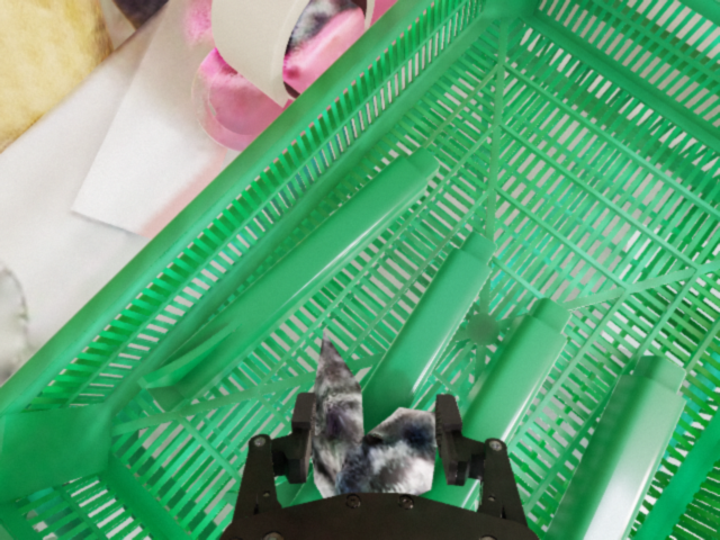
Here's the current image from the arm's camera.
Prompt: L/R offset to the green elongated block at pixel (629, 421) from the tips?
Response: 11.8 centimeters to the right.

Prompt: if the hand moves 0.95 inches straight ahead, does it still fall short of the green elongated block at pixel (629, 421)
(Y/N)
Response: N.

